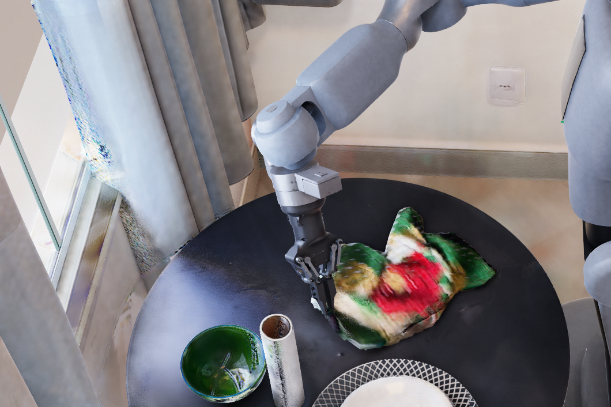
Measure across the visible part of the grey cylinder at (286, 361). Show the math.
Real span ≈ 4.8 cm
Edges: (266, 365), (298, 359)
Span in the image = sqrt((298 - 266)^2 + (365 - 359)^2) = 33 px
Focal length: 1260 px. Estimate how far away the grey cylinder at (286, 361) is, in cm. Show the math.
Distance from the camera = focal length * real span / span in the image = 1260 * 4.8 / 33 = 183.3 cm
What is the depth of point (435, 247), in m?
2.124
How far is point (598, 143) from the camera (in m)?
1.738
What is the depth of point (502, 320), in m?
2.034
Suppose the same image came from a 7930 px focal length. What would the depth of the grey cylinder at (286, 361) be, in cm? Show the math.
Distance from the camera = focal length * real span / span in the image = 7930 * 4.8 / 33 = 1153.5 cm
